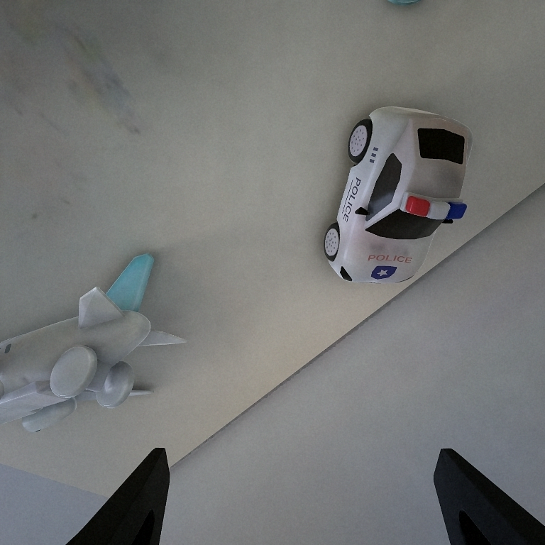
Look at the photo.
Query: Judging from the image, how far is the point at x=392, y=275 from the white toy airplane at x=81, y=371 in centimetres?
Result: 24.0
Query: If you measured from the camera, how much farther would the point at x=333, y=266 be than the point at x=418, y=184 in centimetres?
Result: 6.3
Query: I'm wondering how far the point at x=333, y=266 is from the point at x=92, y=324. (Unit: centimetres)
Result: 18.6
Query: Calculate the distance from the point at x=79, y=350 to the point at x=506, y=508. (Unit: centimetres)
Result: 23.7
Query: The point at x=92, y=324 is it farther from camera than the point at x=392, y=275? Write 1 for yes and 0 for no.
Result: 0
